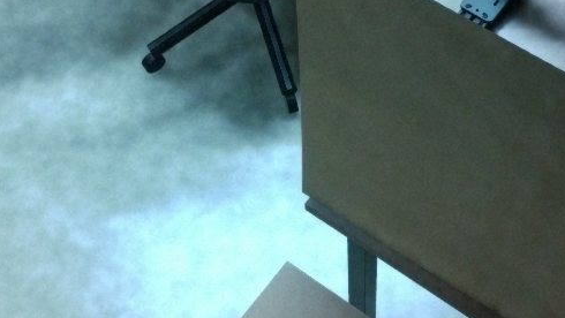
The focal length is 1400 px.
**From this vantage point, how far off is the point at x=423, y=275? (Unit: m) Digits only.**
2.44

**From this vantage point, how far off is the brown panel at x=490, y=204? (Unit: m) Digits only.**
2.12

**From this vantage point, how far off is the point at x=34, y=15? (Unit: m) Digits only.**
3.62

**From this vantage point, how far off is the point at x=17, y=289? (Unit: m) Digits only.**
3.26

